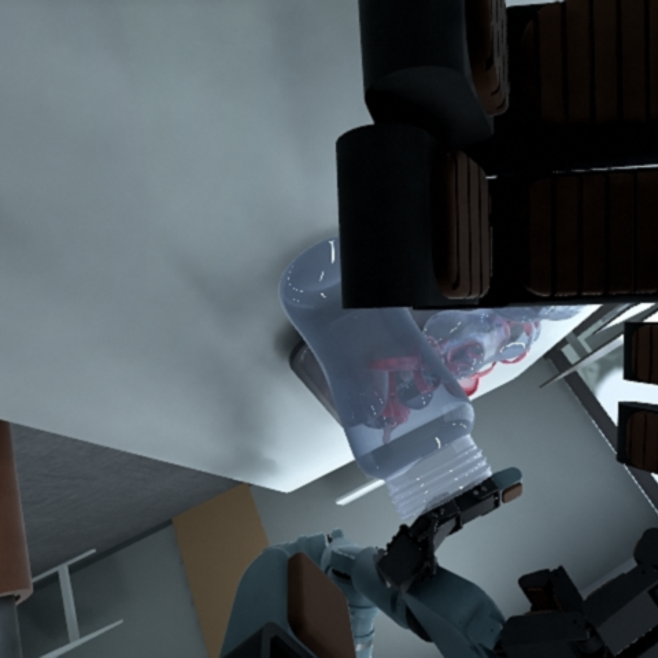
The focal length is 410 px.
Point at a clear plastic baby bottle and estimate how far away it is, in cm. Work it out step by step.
Location: (390, 425)
Edge pixels: (319, 242), (448, 500)
Span in the image = √((448 − 319)² + (500 − 242)²) = 288 px
True span ≈ 13.9 cm
Distance from the camera = focal length × true span / span in the image = 410 × 13.9 / 288 = 19.8 cm
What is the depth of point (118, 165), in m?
0.137
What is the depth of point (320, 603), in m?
0.081
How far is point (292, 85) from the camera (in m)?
0.141
